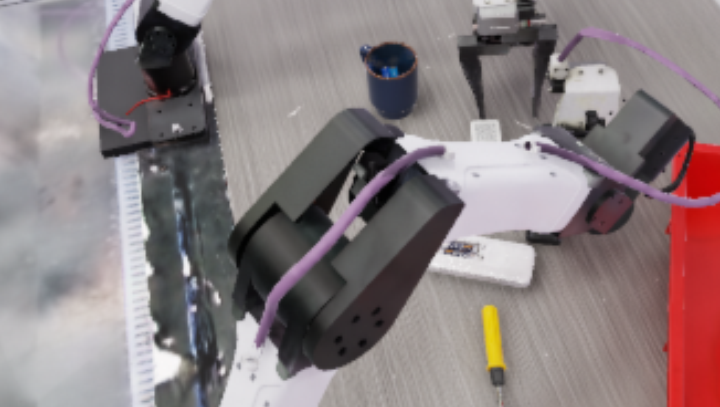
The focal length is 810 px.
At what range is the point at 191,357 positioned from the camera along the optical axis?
85.6 centimetres

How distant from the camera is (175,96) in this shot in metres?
1.053

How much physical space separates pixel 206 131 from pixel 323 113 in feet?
0.490

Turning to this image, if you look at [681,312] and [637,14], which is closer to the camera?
[681,312]

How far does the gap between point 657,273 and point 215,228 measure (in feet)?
1.647

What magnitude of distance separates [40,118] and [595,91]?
28.45 inches

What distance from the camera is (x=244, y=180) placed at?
39.03 inches

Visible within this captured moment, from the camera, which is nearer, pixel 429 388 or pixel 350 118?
pixel 350 118

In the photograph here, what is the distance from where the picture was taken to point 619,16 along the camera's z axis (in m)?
1.101

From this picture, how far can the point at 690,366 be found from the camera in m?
0.794

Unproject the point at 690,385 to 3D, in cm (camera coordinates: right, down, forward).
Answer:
(32.8, 18.1, 78.2)

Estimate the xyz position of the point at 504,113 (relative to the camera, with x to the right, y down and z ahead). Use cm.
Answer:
(18.4, -11.3, 101.6)

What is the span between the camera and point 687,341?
31.88 inches

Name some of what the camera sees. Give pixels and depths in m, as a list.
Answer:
- dark blue mug [400,96]: 0.982 m
- white remote control [520,264]: 0.862 m
- yellow screwdriver [491,332]: 0.823 m

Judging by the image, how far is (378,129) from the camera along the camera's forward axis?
1.528 feet

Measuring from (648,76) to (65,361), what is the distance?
0.780m

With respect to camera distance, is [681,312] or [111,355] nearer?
[681,312]

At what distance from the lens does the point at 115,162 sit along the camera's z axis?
102.8cm
